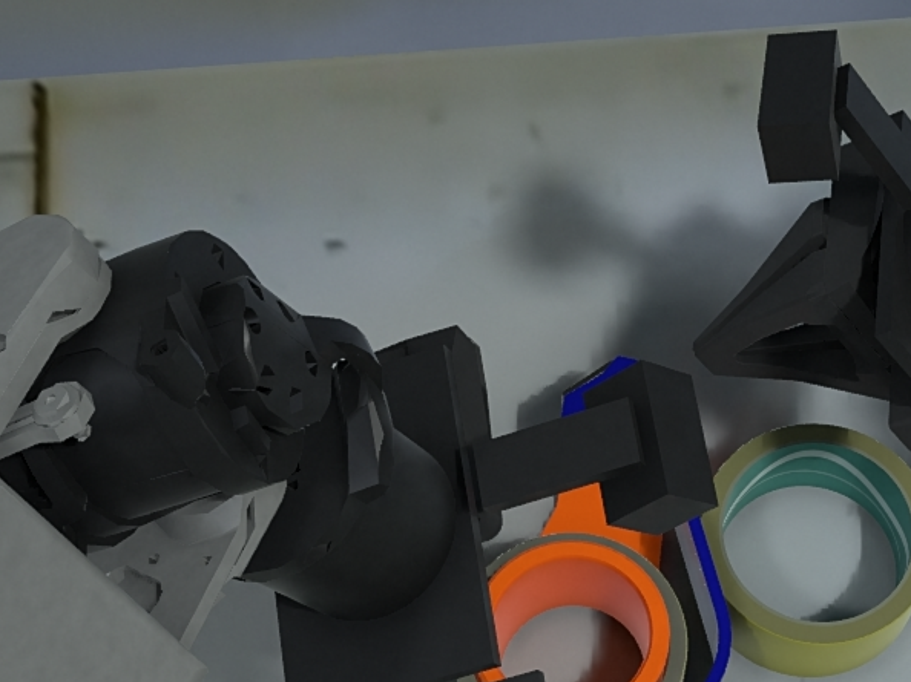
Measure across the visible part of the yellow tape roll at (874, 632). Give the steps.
Real span: about 10.1 cm
Opposite edges: (794, 424), (854, 668)
Span in pixels = sqrt((854 - 794)^2 + (668 - 424)^2) = 251 px
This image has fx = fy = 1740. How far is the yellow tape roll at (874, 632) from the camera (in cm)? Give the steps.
Distance from the camera = focal length * real span / span in pixels = 1740 * 10.1 / 251 = 70.0 cm
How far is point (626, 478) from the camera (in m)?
0.493
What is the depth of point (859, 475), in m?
0.720
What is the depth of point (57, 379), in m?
0.382
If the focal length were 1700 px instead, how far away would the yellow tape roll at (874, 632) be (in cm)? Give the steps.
Distance from the camera = focal length * real span / span in pixels = 1700 * 10.1 / 251 = 68.4 cm
